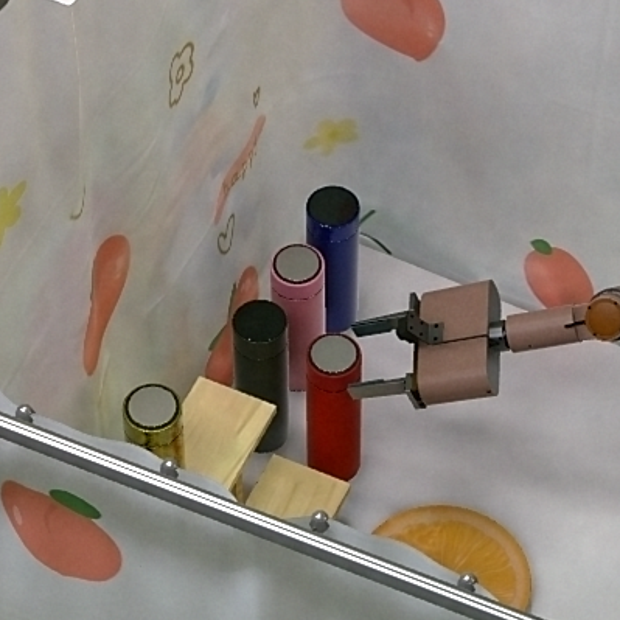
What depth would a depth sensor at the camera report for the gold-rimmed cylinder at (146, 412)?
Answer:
around 3.54 metres
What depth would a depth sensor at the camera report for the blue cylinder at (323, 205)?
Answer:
around 3.93 metres
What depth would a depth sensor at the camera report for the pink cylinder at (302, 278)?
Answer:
around 3.87 metres
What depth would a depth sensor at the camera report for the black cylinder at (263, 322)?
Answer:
around 3.82 metres
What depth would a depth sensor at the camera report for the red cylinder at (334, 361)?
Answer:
around 3.80 metres
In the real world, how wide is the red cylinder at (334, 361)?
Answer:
around 0.06 metres
